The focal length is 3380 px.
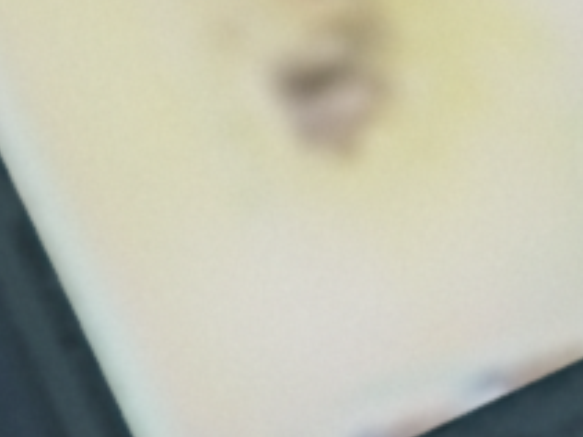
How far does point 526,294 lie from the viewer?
34.7 centimetres

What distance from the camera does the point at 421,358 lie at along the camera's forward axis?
1.135ft

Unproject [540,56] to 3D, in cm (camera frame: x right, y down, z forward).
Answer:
(2.6, -1.7, 35.1)

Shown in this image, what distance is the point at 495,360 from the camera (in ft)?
1.134

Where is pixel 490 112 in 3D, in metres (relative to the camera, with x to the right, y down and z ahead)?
(0.021, -0.011, 0.350)

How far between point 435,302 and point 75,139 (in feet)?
0.134

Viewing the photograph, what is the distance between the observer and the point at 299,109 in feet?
1.152

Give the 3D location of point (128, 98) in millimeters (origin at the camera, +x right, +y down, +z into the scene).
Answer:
(-17, -13, 352)

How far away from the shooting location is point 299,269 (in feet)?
1.142

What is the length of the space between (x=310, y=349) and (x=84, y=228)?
27 millimetres

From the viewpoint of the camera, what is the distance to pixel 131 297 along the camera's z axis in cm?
34.8

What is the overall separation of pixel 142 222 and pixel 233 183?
1.0 centimetres

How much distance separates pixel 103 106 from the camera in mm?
352

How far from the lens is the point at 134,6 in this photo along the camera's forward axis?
1.161 ft

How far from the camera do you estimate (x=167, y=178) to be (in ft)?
1.149

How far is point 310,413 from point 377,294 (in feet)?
0.046

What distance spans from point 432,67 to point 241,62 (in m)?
0.020
